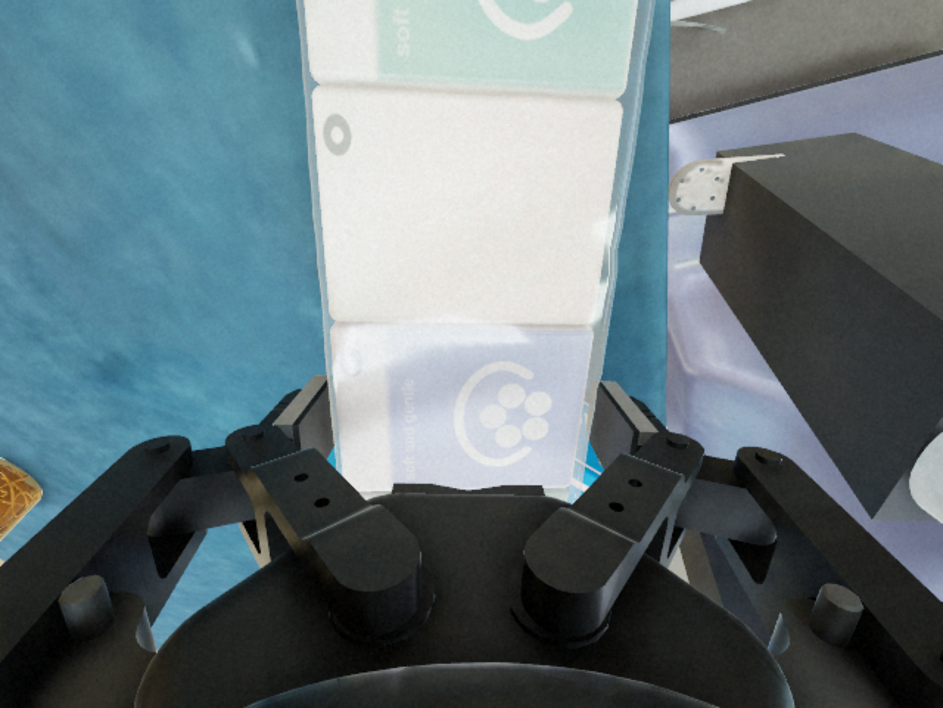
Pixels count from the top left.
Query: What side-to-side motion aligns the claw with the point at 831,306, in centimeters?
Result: 26.6cm right
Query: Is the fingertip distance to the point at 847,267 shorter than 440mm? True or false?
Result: true
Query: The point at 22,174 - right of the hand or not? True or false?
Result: false
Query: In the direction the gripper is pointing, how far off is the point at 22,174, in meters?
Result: 0.079m
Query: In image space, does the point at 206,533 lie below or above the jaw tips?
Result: below
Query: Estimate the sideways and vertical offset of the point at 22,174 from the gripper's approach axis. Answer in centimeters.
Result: 20.4cm left, 7.7cm up
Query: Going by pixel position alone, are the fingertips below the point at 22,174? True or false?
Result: true
